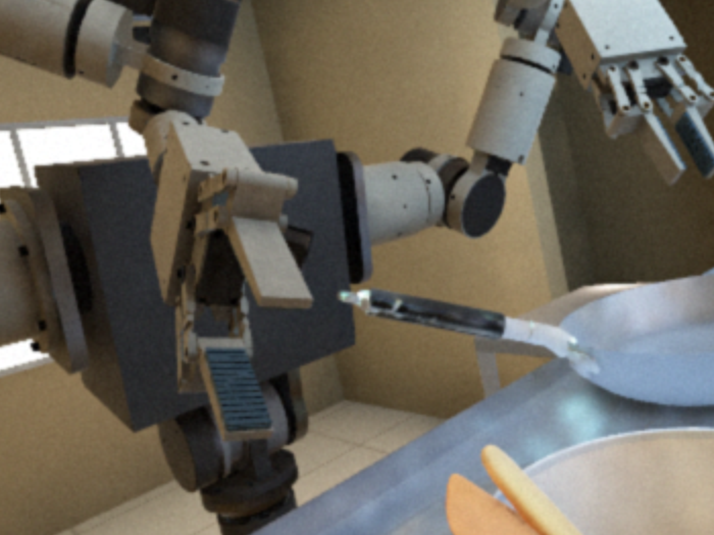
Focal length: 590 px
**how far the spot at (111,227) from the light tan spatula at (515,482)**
44.2 cm

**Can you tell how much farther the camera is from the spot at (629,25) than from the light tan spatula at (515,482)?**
21.0 cm

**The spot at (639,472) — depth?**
33.1 cm

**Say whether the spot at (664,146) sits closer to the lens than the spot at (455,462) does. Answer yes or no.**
yes

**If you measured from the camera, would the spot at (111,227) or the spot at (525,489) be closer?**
the spot at (525,489)

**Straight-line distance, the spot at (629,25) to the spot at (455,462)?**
41.3 cm

